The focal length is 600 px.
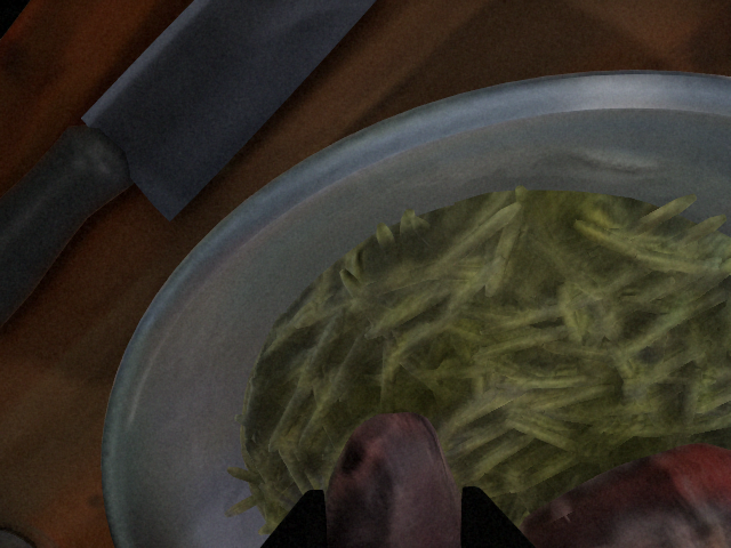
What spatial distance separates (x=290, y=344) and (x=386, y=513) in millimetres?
35

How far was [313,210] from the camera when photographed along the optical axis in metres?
0.09

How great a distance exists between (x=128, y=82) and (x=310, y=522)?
9.0cm

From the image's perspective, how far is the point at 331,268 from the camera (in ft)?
0.36

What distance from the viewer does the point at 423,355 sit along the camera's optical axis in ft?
0.37

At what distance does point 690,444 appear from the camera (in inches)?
4.73

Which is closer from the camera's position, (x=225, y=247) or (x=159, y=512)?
(x=225, y=247)

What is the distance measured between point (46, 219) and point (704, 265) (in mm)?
130

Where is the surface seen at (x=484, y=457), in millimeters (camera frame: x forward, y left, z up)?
(125, -25, -38)

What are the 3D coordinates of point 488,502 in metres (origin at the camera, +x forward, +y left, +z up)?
(0.097, -0.020, -0.037)

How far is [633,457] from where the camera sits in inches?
4.81

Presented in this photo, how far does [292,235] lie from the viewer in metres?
0.10

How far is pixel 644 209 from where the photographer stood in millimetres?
103

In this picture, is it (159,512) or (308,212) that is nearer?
(308,212)

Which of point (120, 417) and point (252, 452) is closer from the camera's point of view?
point (120, 417)

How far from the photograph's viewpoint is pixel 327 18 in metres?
0.12

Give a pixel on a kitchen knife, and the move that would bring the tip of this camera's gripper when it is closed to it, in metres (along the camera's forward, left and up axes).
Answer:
(246, 56), offset (0.009, 0.029, 0.086)

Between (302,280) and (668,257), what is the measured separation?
0.07m
